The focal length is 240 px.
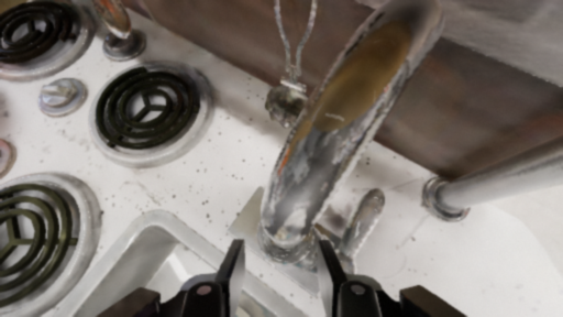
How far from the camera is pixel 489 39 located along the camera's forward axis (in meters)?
0.104

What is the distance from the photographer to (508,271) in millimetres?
209

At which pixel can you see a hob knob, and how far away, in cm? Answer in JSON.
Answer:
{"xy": [55, 95], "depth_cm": 26.6}

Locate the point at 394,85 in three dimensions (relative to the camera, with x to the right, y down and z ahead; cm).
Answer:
(2.3, -1.5, 5.0)

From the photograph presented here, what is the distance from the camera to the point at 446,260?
0.699ft

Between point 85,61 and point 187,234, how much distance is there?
0.261 meters

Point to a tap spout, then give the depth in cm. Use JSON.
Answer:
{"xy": [370, 69], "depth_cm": 4.8}

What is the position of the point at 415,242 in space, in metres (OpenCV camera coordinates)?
(0.122, 0.077, 0.219)

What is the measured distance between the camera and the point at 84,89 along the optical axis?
0.278 meters

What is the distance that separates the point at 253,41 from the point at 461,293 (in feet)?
0.970

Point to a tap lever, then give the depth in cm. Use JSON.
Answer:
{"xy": [360, 229], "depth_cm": 17.0}

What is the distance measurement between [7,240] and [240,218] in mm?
214

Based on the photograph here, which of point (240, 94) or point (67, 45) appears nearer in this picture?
point (240, 94)

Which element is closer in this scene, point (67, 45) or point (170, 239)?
point (170, 239)

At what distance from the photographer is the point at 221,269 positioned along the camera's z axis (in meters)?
0.096

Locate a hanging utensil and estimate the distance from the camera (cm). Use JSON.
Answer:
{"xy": [286, 95], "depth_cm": 18.1}

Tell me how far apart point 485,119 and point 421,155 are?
73 mm

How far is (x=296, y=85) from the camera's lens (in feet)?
0.523

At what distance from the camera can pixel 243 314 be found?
23.6 cm

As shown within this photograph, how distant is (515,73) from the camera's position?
131 millimetres

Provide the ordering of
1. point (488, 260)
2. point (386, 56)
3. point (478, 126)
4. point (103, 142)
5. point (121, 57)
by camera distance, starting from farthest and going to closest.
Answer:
point (121, 57)
point (103, 142)
point (488, 260)
point (478, 126)
point (386, 56)
